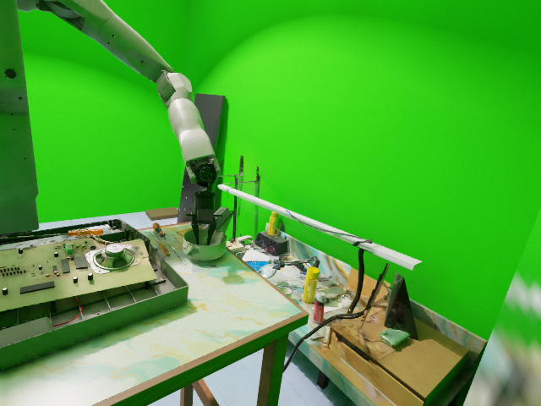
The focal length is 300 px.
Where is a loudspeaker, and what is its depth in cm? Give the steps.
Pixel: (103, 258)
Opposite edges: (87, 252), (134, 265)
Apparent size = √((134 - 87)² + (265 - 252)²) = 49 px
Real size ≈ 11.7 cm
Depth = focal length · real size / apparent size = 300 · 11.7 / 49 = 71.6 cm
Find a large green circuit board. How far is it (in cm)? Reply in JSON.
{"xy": [46, 272], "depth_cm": 64.1}
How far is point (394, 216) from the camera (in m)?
1.53
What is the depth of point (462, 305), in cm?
131.8
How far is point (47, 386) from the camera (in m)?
0.46
